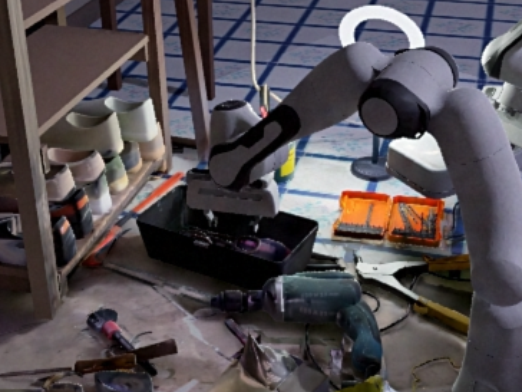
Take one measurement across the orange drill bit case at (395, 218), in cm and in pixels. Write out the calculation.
Real span ~ 25.1 cm
Edges: (342, 212), (440, 224)
Span in pixels = sqrt((440 - 342)**2 + (224 - 212)**2) = 99 px
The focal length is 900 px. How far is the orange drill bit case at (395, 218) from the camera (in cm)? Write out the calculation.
Depth = focal length * real span / span in pixels = 900 * 25.1 / 99 = 228.2 cm
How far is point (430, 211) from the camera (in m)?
2.32
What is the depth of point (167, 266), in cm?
213.1
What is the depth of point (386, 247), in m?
2.18
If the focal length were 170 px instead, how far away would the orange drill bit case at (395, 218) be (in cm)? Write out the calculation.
Depth = focal length * real span / span in pixels = 170 * 25.1 / 99 = 43.1 cm
